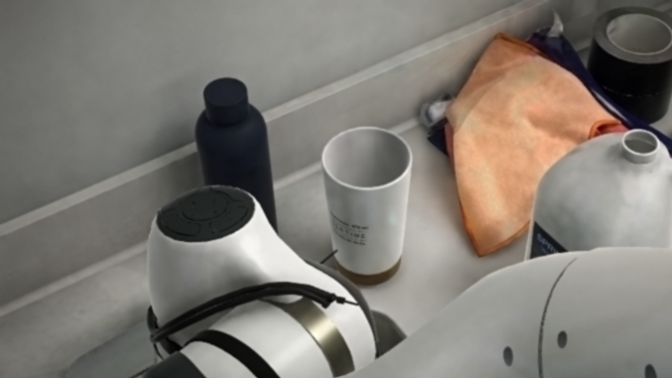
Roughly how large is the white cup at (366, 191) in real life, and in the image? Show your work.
Actual span ~ 17.2 cm
Opposite edges: (366, 126), (366, 285)
Span in pixels = 285 - 126 = 159 px
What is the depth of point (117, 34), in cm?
99.0
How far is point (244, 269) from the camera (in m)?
0.706
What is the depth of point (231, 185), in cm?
105.6
